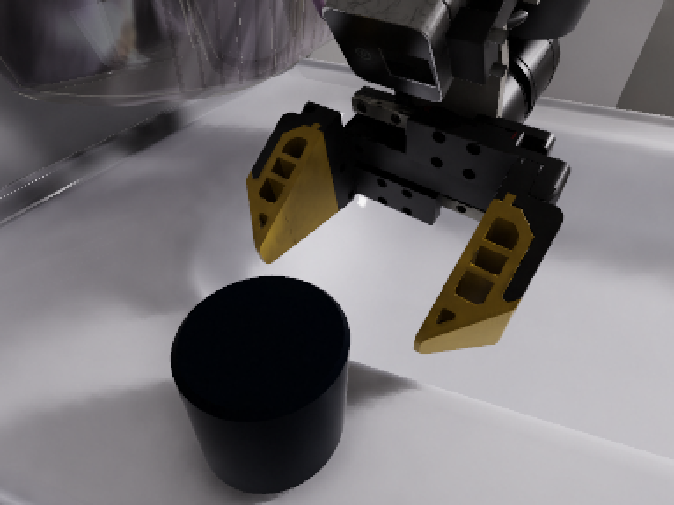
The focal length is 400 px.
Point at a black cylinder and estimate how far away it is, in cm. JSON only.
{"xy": [236, 342], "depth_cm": 11.5}
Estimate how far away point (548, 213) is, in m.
0.144
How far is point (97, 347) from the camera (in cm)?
16.8
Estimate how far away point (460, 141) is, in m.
0.168
